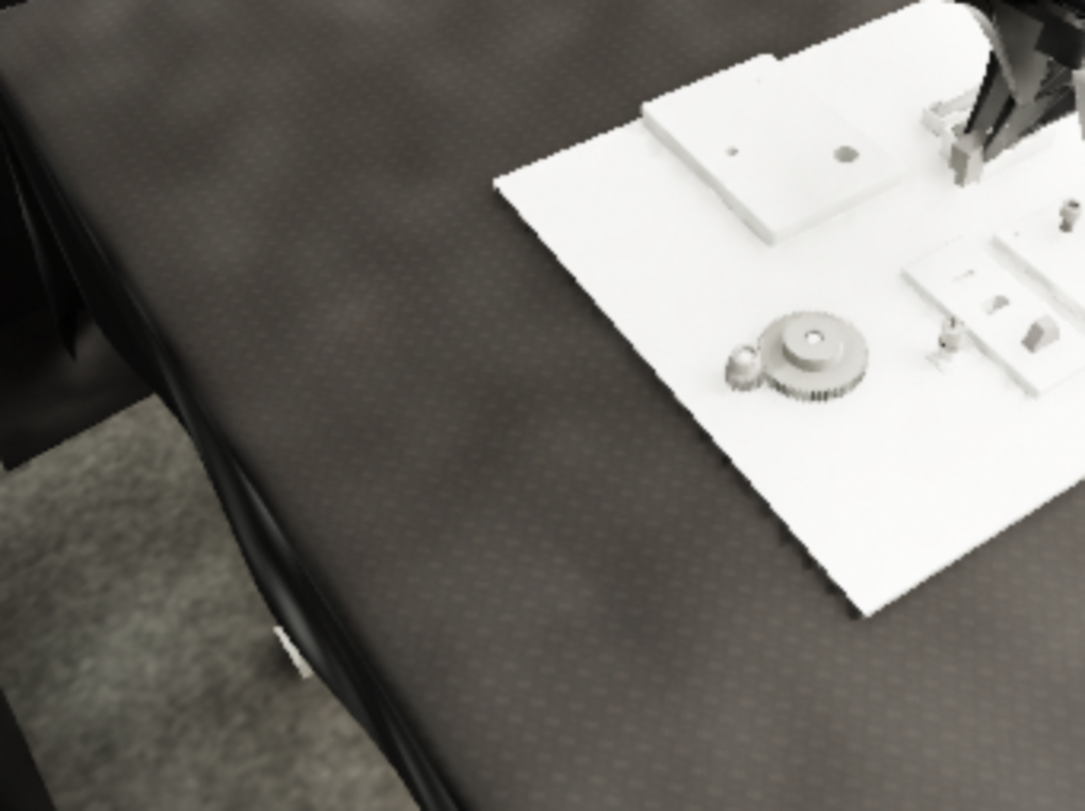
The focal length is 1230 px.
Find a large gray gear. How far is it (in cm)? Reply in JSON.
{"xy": [800, 364], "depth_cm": 67.5}
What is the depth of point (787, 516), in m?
0.63
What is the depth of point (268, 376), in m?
0.70
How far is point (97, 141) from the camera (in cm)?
83.4
